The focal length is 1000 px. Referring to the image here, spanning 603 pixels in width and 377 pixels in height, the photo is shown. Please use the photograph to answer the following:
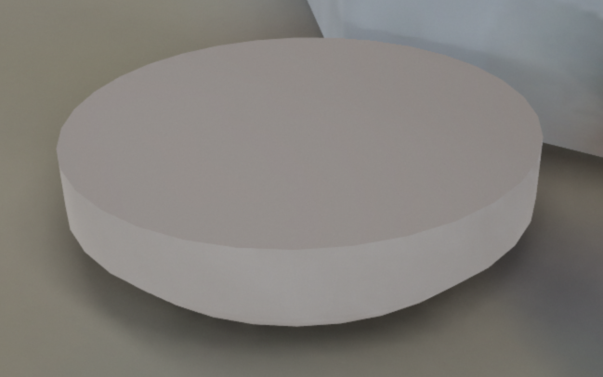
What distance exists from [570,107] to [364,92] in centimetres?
3.6

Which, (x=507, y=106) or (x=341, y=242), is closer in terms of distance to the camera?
(x=341, y=242)

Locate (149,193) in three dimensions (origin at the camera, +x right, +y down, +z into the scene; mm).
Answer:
(-21, 1, 134)

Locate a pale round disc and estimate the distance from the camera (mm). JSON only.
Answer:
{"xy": [332, 171], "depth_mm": 138}

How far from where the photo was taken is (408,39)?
0.184 m

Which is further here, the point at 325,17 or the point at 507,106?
the point at 325,17

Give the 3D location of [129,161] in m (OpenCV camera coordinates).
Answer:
(-0.025, -0.004, 0.142)

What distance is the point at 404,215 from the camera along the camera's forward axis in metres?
0.127

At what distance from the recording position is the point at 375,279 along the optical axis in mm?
125

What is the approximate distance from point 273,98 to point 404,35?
0.118ft

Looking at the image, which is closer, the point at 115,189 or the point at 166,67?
the point at 115,189

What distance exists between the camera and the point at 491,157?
0.141 metres

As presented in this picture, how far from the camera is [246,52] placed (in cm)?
17.8

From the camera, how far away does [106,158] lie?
5.64 inches

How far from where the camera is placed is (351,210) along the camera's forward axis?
129 millimetres

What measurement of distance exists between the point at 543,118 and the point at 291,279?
71mm

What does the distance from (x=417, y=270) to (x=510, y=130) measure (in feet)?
0.107

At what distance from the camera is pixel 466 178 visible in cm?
13.6
